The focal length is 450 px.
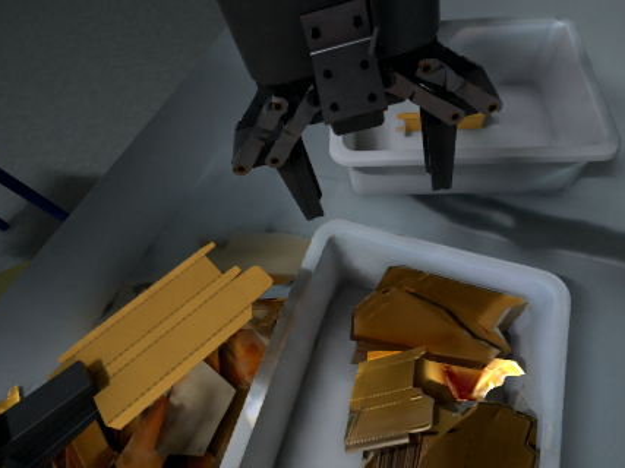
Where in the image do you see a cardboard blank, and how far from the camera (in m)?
(150, 367), 0.276 m

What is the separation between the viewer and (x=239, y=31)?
0.642 feet

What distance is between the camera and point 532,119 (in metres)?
0.605

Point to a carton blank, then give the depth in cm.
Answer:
[195, 420], 42.2 cm

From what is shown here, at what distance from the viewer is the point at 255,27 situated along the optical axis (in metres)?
0.191

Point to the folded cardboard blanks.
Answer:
[403,332]

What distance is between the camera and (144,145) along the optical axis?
658mm

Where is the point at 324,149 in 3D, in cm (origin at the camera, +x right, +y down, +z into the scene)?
(1.6, -11.5, 61.9)

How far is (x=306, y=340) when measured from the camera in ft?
1.450

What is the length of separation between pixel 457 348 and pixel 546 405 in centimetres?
8.0

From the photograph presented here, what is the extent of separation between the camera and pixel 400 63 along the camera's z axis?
0.713ft

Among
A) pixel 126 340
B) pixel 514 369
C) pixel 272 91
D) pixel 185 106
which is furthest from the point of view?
pixel 185 106

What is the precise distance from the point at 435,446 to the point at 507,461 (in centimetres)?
5.2

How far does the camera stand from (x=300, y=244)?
52.1 cm

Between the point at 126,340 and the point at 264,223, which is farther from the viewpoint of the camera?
the point at 264,223

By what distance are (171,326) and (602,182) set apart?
52.9cm

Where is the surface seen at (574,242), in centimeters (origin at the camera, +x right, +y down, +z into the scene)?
(30.1, 0.9, 50.7)

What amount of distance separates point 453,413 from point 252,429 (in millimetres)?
159

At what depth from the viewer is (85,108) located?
6.038ft

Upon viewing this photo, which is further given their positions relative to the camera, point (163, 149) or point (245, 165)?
point (163, 149)
